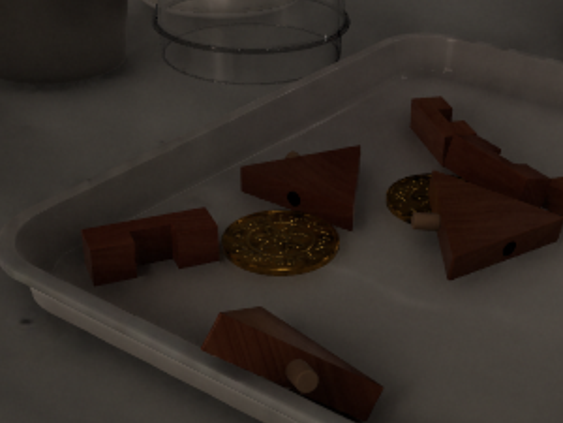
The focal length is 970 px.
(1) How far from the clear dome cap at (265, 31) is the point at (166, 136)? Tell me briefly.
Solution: Around 2.6 inches.
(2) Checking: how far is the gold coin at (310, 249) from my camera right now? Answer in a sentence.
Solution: The gold coin at (310, 249) sits about 11.2 inches away.
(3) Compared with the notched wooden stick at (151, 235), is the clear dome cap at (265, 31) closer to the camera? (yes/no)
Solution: No.
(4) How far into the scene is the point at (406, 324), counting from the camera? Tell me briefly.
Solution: Depth: 10.1 inches.
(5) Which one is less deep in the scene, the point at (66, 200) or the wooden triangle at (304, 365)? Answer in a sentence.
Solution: The wooden triangle at (304, 365) is the nearer one.
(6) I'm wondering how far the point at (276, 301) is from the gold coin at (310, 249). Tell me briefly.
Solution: Somewhere around 1.0 inches.
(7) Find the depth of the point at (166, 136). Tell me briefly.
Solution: 14.4 inches from the camera.
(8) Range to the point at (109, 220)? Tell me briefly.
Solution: 11.6 inches from the camera.
